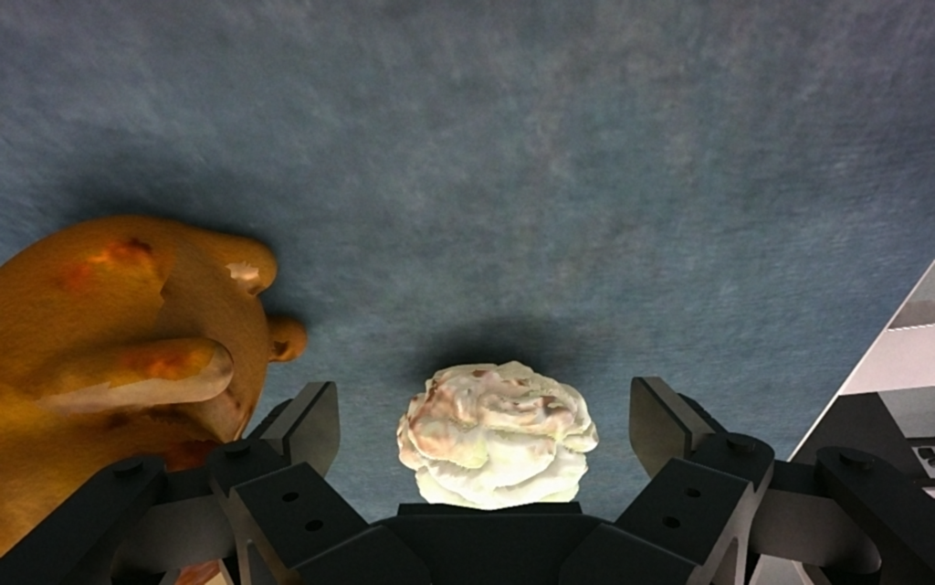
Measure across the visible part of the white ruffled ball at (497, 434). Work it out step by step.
Real span ≈ 12.1 cm
Edge pixels: (398, 442), (595, 428)
Apparent span = √((595 - 398)² + (442 - 428)²) = 197 px
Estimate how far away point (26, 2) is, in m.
0.173
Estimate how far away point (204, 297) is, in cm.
22.1
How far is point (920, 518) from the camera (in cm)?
7.7
